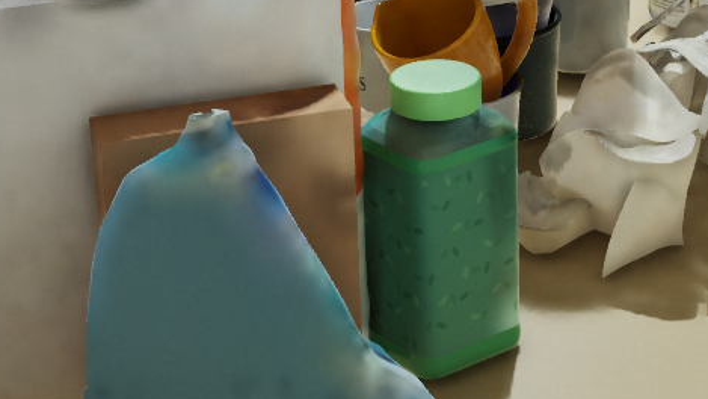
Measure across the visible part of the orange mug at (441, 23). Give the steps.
Real span: about 11.9 cm
Opposite edges: (375, 4), (528, 49)
Span in the image = sqrt((528 - 375)^2 + (49 - 4)^2) = 159 px
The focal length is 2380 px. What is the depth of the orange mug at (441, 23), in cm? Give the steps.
Distance = focal length * real span / span in the image = 2380 * 11.9 / 159 = 178.1 cm
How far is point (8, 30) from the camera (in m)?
1.38
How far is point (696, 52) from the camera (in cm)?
166.1
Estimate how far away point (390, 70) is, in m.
1.74
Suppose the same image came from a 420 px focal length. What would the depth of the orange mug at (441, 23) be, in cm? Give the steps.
Distance = focal length * real span / span in the image = 420 * 11.9 / 159 = 31.4 cm
